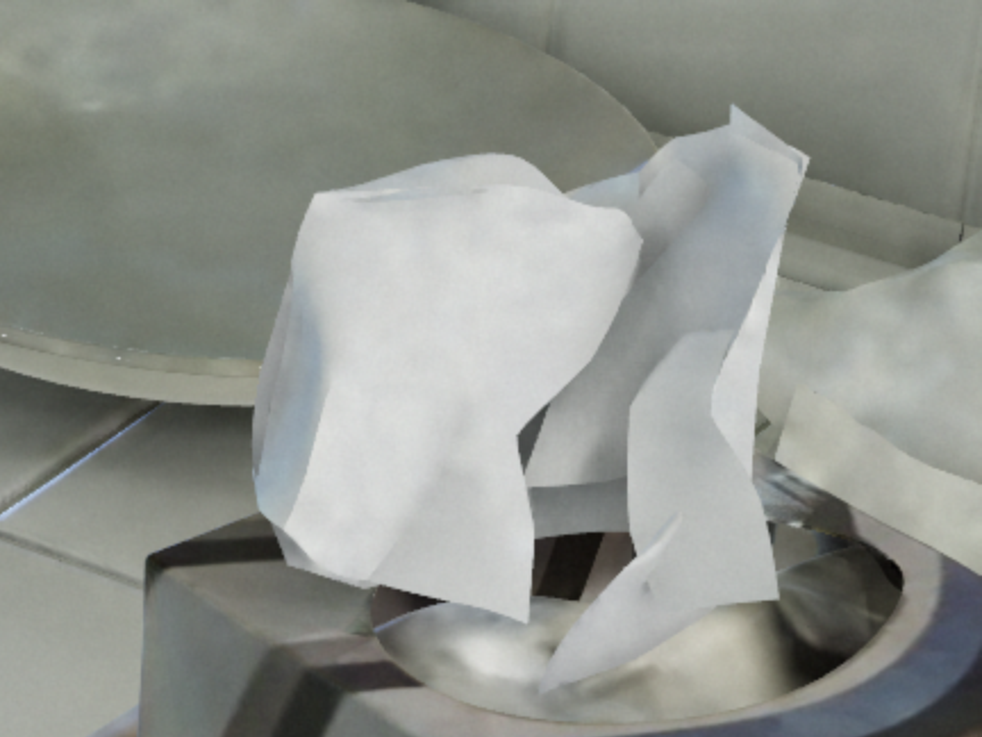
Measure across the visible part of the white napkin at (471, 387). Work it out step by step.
Physical size ≈ 7.8 cm
Endpoints: (259, 373), (756, 407)
Size in the image = √((756 - 259)² + (407 - 373)²) = 498 px
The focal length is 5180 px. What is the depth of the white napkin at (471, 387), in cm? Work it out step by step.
Distance = focal length × physical size / size in the image = 5180 × 7.8 / 498 = 81.1 cm
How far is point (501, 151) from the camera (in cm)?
123.3
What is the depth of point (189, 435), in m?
1.136
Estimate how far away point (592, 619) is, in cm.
77.9
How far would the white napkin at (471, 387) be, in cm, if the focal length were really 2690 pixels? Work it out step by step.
Distance = focal length × physical size / size in the image = 2690 × 7.8 / 498 = 42.1 cm
